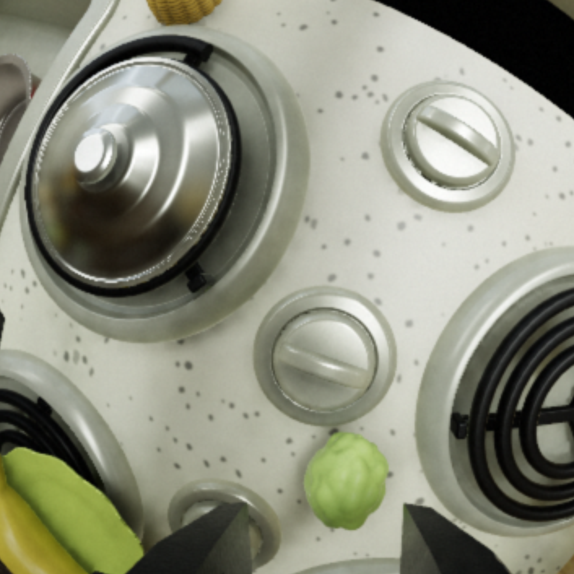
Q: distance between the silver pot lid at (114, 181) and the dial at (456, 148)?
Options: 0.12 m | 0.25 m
0.12 m
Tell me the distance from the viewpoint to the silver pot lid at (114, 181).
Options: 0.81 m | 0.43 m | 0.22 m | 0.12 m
0.12 m
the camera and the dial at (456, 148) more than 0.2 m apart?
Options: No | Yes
No
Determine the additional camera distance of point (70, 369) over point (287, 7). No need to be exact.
0.02 m
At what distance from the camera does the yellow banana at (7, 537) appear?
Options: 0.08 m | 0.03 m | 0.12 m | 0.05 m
0.12 m
